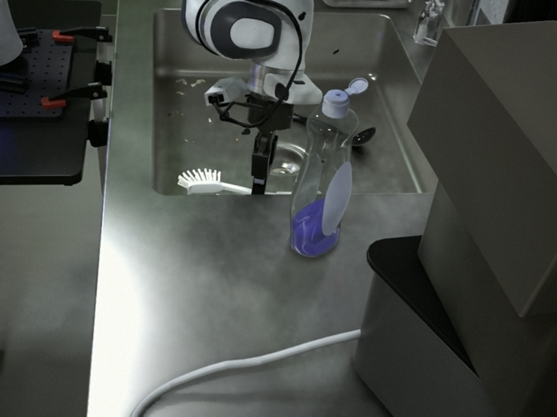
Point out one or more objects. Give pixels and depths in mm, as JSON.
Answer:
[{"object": "white brush", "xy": [192, 188], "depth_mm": 1330}, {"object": "dish soap bottle", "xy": [319, 233], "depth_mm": 1126}, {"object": "black spoon", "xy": [356, 140], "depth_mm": 1680}]

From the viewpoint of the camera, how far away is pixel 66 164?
1257 mm

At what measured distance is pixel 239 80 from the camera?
130.8cm

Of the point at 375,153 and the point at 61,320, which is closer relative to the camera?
the point at 375,153

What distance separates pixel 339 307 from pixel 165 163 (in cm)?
60.8

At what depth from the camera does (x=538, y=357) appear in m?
0.658

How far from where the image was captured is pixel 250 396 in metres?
0.963

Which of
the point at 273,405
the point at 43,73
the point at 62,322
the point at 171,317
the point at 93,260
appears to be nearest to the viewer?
the point at 273,405

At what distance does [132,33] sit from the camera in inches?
63.51

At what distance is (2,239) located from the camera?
7.702 feet

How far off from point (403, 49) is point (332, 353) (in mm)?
858

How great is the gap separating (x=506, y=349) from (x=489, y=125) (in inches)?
8.47

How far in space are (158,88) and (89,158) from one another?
3.274 ft

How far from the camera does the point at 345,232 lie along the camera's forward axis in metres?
1.207

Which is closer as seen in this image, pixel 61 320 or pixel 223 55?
pixel 223 55

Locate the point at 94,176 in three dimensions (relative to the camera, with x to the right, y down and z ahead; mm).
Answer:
(-615, -108, 2609)

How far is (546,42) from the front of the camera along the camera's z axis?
69.5cm

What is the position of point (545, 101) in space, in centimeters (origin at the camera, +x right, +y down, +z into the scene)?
(21.3, -8.6, 62.1)
